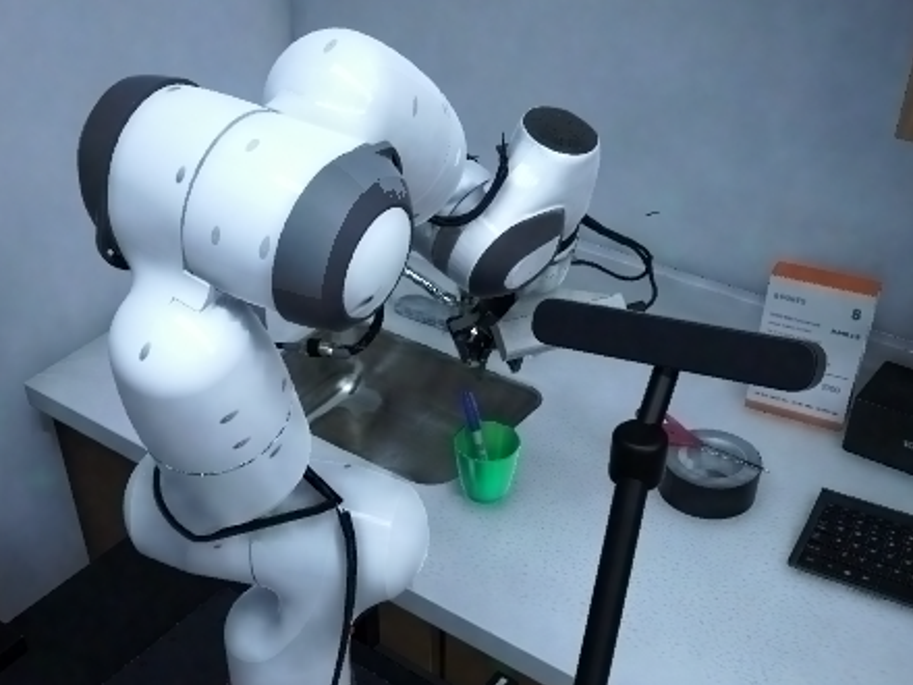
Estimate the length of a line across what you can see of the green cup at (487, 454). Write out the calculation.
Real size ≈ 10.1 cm
Opposite edges: (487, 421), (487, 503)
Apparent size = 503 - 421 = 82 px
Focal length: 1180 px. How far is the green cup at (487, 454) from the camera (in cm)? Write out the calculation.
Distance from the camera = focal length · real size / apparent size = 1180 · 10.1 / 82 = 145.3 cm
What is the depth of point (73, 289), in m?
1.713
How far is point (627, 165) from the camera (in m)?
1.617
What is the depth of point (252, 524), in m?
0.883
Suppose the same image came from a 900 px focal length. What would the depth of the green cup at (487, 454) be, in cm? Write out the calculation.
Distance from the camera = focal length · real size / apparent size = 900 · 10.1 / 82 = 110.9 cm
